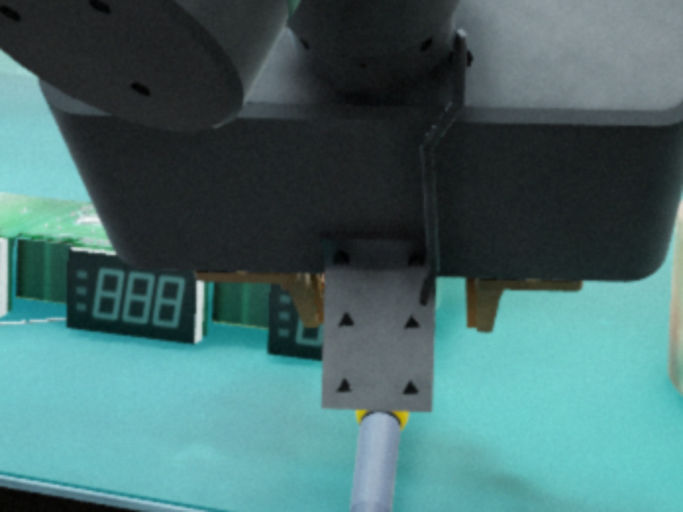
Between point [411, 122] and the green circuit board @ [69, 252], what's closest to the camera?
point [411, 122]
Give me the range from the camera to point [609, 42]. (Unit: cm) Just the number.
45.7
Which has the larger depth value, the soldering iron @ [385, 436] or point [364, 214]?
soldering iron @ [385, 436]
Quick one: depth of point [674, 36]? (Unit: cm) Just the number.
45.6
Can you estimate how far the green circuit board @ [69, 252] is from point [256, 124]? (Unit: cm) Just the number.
25.2
